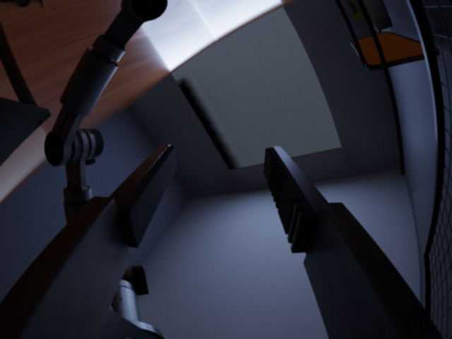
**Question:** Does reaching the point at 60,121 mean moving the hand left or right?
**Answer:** Left.

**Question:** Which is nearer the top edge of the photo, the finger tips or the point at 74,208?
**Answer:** The finger tips.

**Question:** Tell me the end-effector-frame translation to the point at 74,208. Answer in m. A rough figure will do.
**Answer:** 0.28 m left, 0.16 m down and 0.19 m forward.

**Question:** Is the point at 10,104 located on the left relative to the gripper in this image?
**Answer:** Yes.

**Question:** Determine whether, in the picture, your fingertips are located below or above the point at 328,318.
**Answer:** Above.

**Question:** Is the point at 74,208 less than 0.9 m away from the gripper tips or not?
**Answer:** Yes.

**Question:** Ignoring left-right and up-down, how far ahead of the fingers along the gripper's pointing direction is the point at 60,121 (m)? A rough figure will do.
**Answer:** 0.20 m.

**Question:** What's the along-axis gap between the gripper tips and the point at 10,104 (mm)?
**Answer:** 33 mm.

